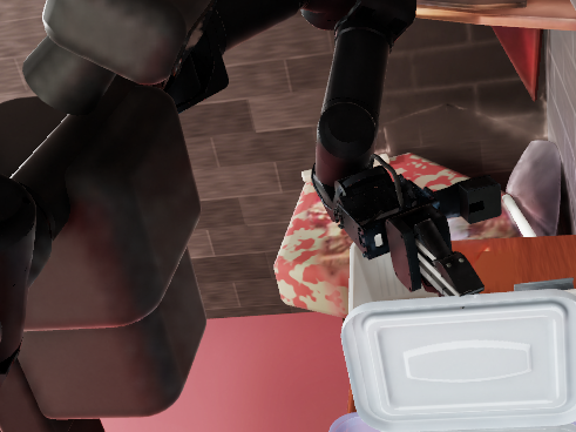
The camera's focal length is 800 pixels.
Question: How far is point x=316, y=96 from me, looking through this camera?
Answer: 2.2 m

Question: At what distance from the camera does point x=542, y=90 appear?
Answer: 2.1 m

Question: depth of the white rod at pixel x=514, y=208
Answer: 1.8 m

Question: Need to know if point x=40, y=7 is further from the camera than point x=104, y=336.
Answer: Yep

